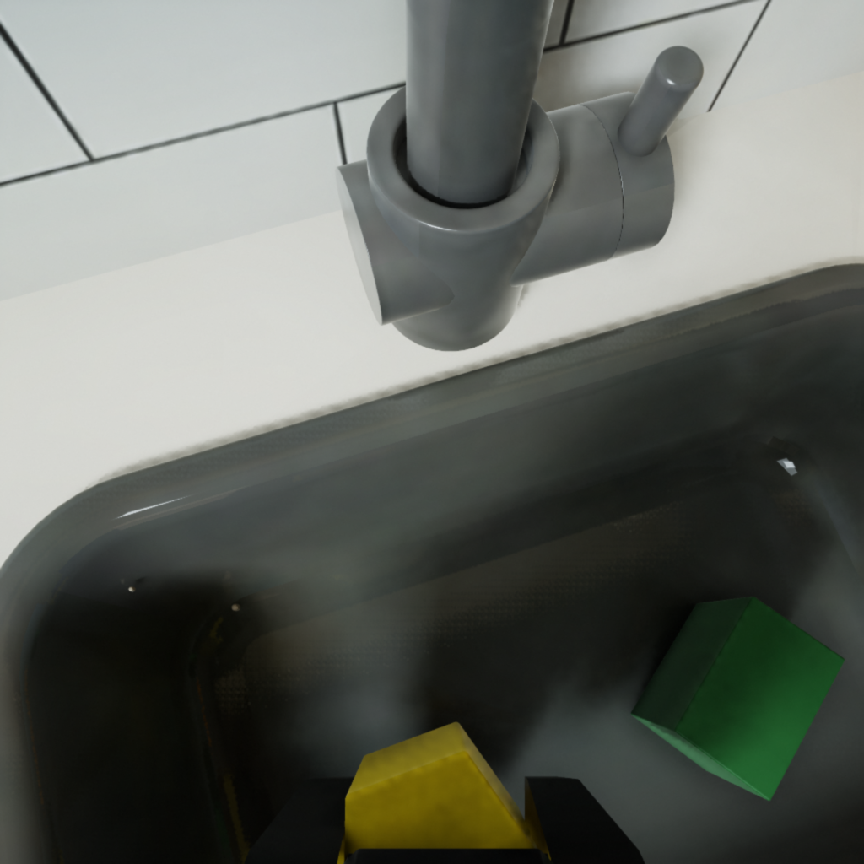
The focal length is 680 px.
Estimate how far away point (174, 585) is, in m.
0.178
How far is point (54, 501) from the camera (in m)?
0.153
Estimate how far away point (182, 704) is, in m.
0.189
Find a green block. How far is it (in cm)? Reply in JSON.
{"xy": [715, 694], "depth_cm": 16.4}
